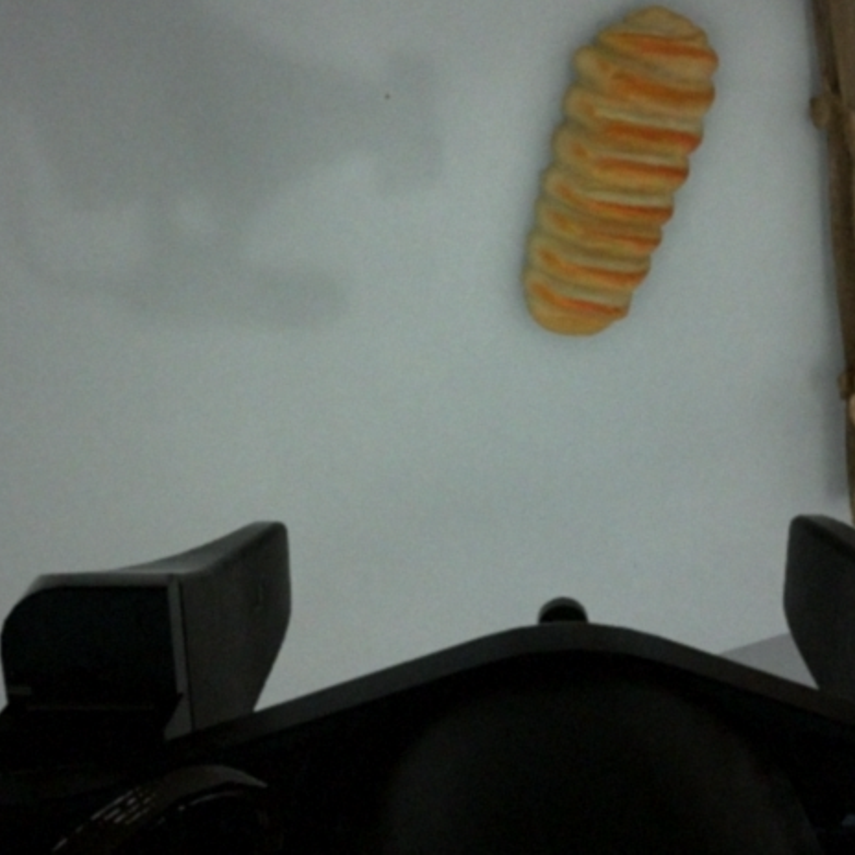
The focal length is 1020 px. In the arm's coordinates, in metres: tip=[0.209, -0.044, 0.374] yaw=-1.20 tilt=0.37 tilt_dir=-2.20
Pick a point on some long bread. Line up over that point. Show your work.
Long bread: at (620, 85)
Going straight down, the gripper lands at: (369, 110)
Error right in the image ~ 0.108 m
Error up in the image ~ 0.013 m
Image right, in the arm's axes = (cos(yaw), sin(yaw)) = (cos(-1.20), sin(-1.20)) = (0.362, -0.932)
Image up, in the arm's axes = (-sin(yaw), cos(yaw)) = (0.932, 0.362)
Move = error right * image right + error up * image up = 0.108 * (0.362, -0.932) + 0.013 * (0.932, 0.362) = (0.051, -0.096) m
New position = tip + move = (0.209, -0.044) + (0.051, -0.096) = (0.260, -0.140) m
Length of the move = sqrt(0.051**2 + (-0.096)**2) = 0.109 m
Lined up to begin with (within 0.02 m)? 0.109 >= 0.02, so no
